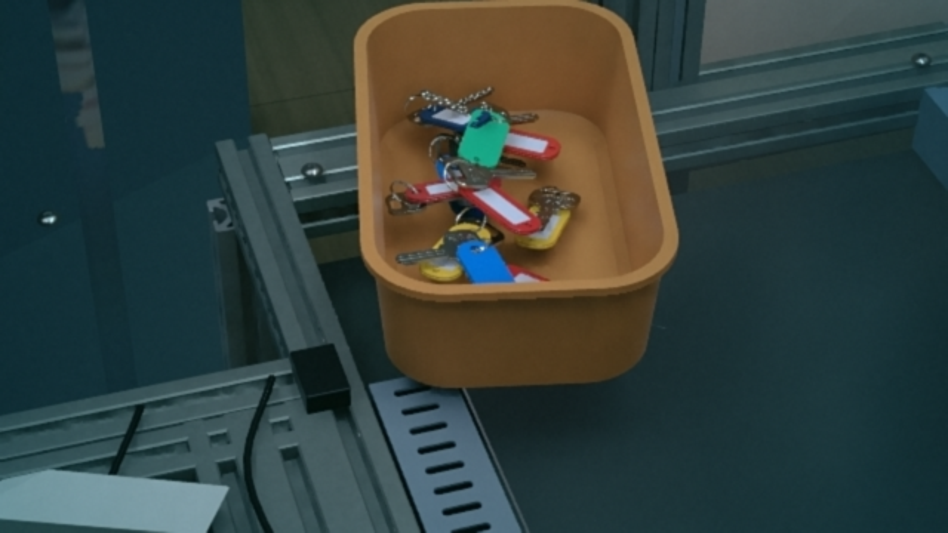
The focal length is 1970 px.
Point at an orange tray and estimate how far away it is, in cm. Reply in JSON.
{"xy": [471, 151], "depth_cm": 103.2}
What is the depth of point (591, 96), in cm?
110.4
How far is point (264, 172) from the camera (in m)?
1.087
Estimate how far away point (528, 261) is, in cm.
102.6
